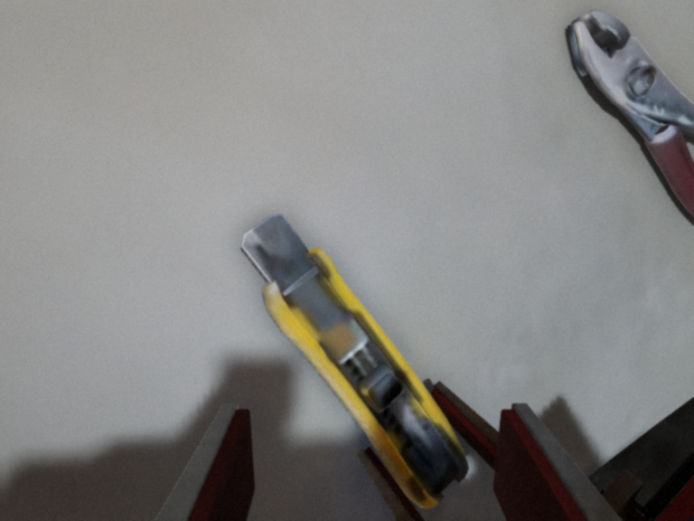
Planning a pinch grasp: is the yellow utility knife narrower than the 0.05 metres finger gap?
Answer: Yes.
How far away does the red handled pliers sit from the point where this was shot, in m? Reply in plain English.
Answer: Roughly 0.222 metres.
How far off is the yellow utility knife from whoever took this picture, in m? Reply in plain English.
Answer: Roughly 0.178 metres.
